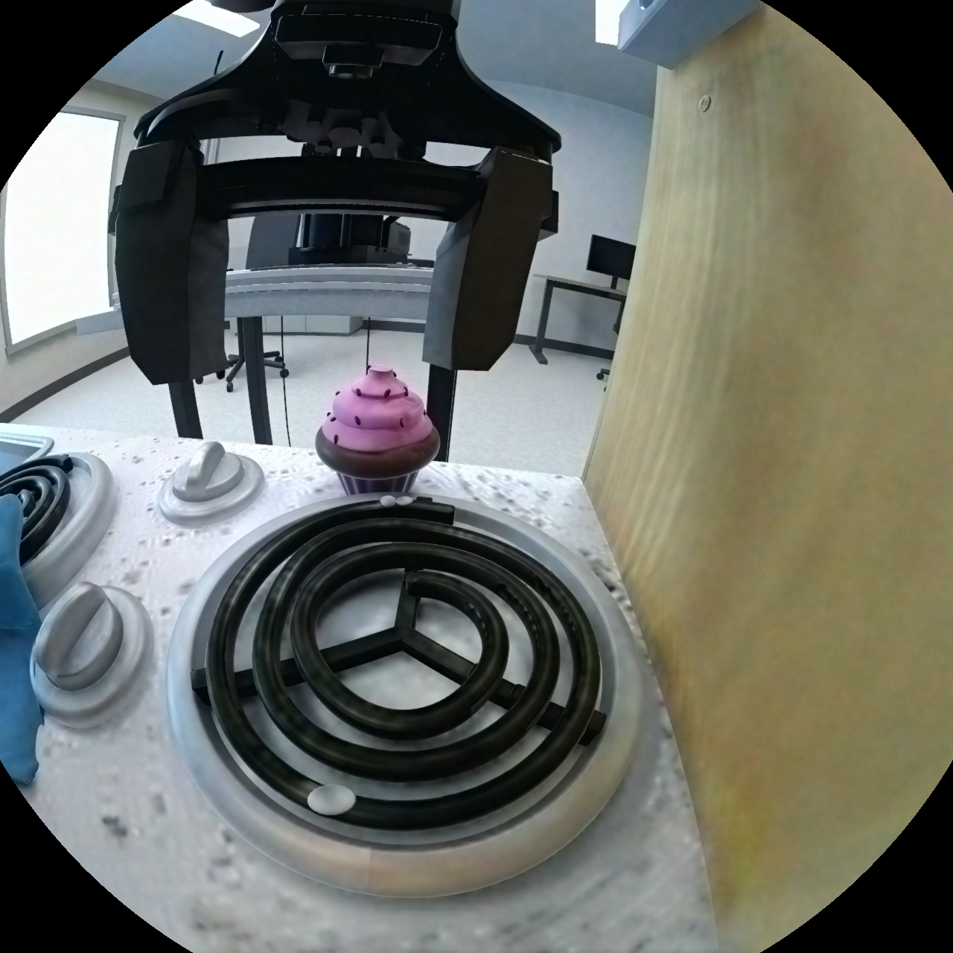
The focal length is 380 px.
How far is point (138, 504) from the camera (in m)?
0.128
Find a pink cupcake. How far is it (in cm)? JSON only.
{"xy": [383, 422], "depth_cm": 13.2}
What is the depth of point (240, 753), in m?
0.051
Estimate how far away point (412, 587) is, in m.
0.101
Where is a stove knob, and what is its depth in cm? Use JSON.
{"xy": [78, 635], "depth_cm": 6.0}
